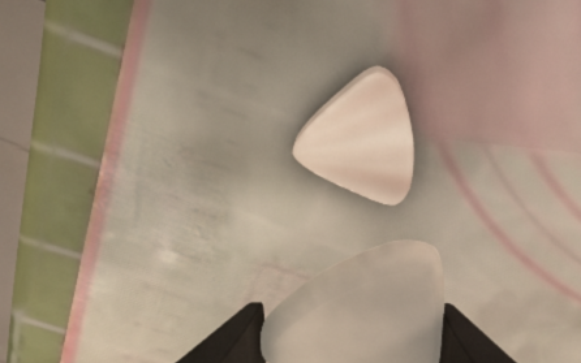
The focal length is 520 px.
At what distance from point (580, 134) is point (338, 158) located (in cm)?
7.8

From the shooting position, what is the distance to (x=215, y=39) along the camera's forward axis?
16.1 cm

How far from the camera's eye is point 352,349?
0.338 ft

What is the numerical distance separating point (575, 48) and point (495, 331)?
0.362 ft

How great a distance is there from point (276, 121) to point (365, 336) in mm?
87

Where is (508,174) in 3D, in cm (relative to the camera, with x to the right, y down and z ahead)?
(7.4, -0.2, 16.5)

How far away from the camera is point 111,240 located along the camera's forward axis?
199mm

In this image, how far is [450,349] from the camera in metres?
0.09

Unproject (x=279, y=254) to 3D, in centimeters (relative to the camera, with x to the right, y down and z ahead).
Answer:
(-0.3, 2.7, 19.2)

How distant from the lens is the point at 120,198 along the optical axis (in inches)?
7.51

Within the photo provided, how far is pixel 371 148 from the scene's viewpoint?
0.16 meters

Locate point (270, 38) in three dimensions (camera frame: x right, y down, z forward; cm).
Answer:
(-0.5, -4.2, 15.8)

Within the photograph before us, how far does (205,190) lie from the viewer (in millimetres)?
184

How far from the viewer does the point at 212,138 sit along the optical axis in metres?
0.17

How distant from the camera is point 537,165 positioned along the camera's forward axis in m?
0.16
